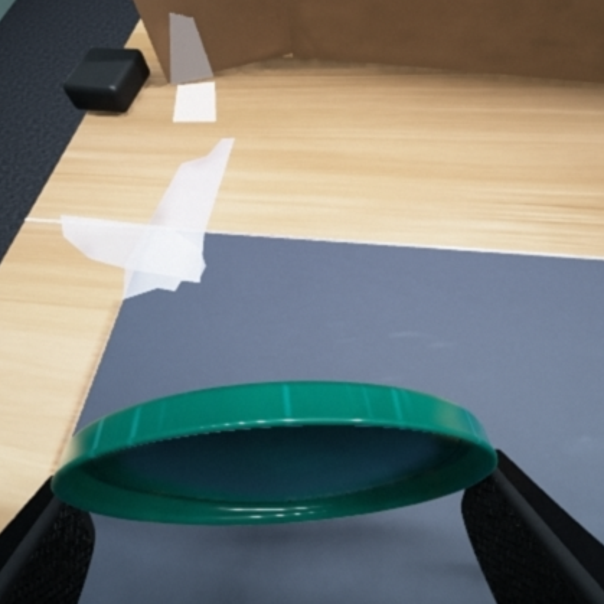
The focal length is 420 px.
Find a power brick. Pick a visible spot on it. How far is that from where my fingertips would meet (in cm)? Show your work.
Where the fingertips would meet: at (279, 489), depth ≈ 9.7 cm
Power brick: at (104, 84), depth ≈ 29.9 cm
Ahead = object depth − fingertip depth = 29.9 − 9.7 = 20.2 cm
Right of the fingertips ≈ -12.7 cm
Down from the fingertips ≈ -19.4 cm
Distance = √(ahead² + right² + down²) = √(20.2² + (-12.7)² + (-19.4)²) = 30.8 cm
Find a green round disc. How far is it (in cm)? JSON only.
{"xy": [299, 473], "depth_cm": 8.8}
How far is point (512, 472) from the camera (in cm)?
8.7
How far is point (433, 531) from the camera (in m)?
0.166
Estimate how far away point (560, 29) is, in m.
0.248
